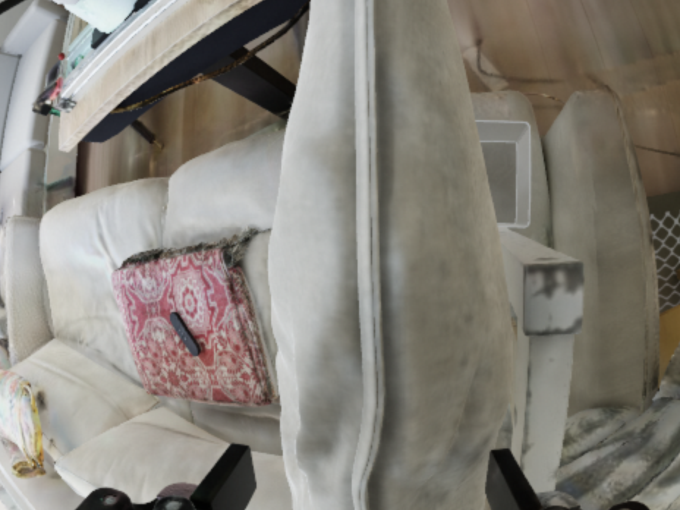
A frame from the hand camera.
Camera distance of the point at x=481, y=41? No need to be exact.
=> About 38 in
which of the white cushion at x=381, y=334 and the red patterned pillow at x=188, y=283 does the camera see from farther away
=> The red patterned pillow
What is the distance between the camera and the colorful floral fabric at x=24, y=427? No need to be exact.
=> About 27 in
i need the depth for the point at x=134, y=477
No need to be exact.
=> About 23 in
